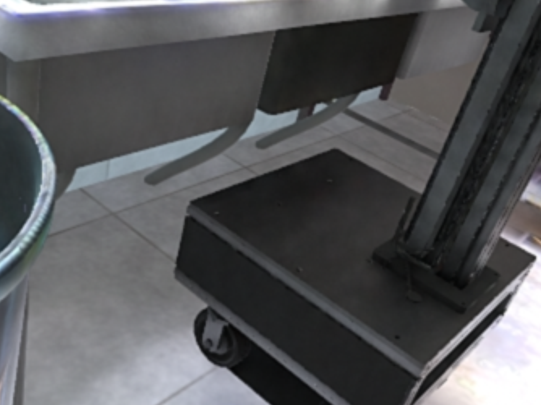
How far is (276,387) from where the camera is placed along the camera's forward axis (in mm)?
1376

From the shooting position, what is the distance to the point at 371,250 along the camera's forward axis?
120.5 cm

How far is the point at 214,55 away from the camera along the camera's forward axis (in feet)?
3.502

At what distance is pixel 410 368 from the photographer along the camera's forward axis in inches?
38.46

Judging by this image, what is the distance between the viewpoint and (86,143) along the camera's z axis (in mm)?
932

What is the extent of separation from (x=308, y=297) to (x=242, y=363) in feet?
1.380

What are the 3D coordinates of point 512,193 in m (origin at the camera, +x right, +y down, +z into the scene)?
(0.380, -0.013, 1.037)

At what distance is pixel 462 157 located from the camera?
1040 millimetres

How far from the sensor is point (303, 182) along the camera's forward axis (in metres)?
1.376

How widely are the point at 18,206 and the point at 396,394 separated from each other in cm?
65.9

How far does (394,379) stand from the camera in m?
0.998

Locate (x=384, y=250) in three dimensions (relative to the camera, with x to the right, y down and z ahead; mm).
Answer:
(208, 90, 1187)

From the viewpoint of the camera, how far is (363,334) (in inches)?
39.99

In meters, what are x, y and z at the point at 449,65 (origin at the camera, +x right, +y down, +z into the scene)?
(0.522, -0.402, 1.931)
